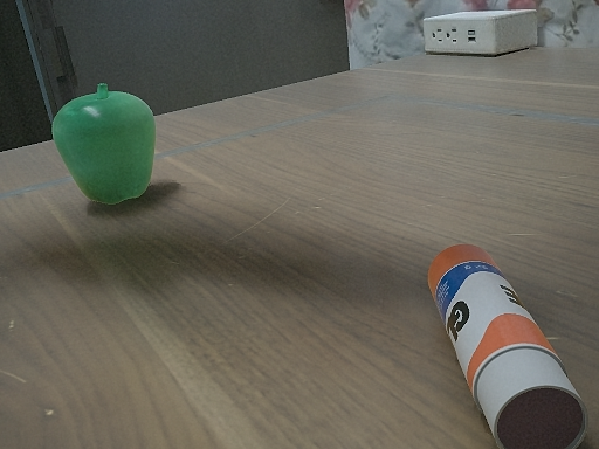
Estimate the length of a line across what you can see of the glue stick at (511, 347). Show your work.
Real span ≈ 2.6 cm
Edges: (463, 373), (541, 332)
Apparent span = √((541 - 463)² + (373 - 332)²) = 88 px
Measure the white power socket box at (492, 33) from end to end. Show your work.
Real span ≈ 15.1 cm
Edges: (423, 36), (536, 32)
Apparent span = √((536 - 423)² + (36 - 32)²) = 113 px
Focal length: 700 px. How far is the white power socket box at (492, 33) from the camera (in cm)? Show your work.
Depth = focal length · real span / apparent span = 700 · 15.1 / 113 = 93.5 cm
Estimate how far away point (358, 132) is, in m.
0.587
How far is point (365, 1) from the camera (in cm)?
104.1
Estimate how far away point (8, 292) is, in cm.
36.6
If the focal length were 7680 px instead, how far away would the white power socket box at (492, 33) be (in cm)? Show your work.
Depth = focal length · real span / apparent span = 7680 · 15.1 / 113 = 1026.3 cm
